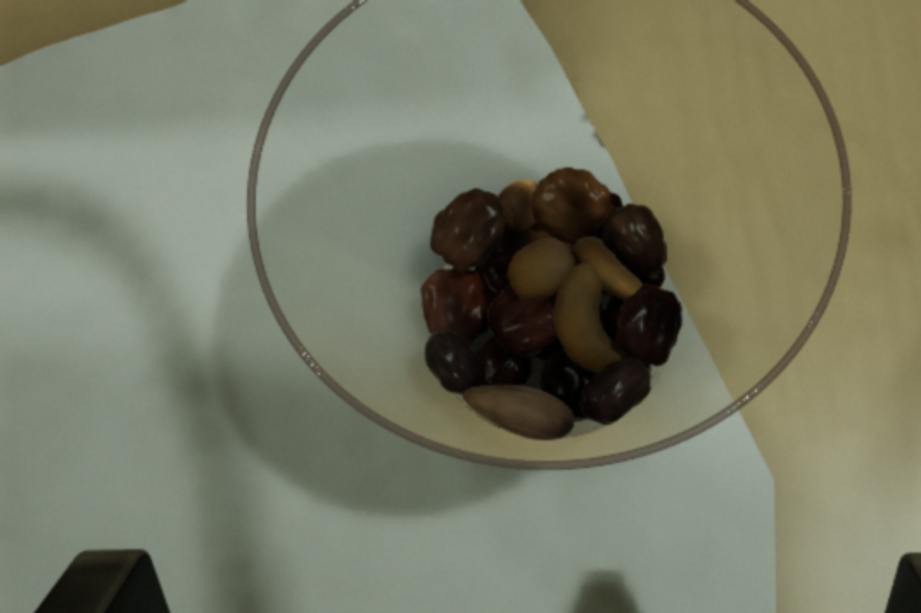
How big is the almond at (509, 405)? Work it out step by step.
Physical size: about 2.3 cm
Opposite edges: (464, 391), (573, 427)
Size in pixels = sqrt((573 - 464)^2 + (427 - 391)^2) = 115 px
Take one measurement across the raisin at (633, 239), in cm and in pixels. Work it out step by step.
Physical size: about 1.6 cm
Opposite edges: (618, 208), (651, 274)
Size in pixels = sqrt((651 - 618)^2 + (274 - 208)^2) = 74 px
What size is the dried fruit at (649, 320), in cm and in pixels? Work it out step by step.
Physical size: about 1.5 cm
Opposite edges: (637, 359), (660, 288)
Size in pixels = sqrt((660 - 637)^2 + (359 - 288)^2) = 75 px
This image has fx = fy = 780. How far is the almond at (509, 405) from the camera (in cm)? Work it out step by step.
Distance from the camera = focal length * physical size / size in pixels = 780 * 2.3 / 115 = 15.6 cm
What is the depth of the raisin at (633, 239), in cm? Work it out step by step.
Distance from the camera = focal length * physical size / size in pixels = 780 * 1.6 / 74 = 16.9 cm
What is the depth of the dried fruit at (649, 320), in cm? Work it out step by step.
Distance from the camera = focal length * physical size / size in pixels = 780 * 1.5 / 75 = 15.6 cm
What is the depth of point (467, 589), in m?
0.158
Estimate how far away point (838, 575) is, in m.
0.161
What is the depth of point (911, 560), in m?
0.086
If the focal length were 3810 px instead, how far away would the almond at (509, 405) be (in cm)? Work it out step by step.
Distance from the camera = focal length * physical size / size in pixels = 3810 * 2.3 / 115 = 76.2 cm
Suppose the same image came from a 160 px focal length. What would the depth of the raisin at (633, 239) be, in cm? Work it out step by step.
Distance from the camera = focal length * physical size / size in pixels = 160 * 1.6 / 74 = 3.5 cm
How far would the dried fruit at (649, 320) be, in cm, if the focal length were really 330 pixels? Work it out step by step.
Distance from the camera = focal length * physical size / size in pixels = 330 * 1.5 / 75 = 6.6 cm
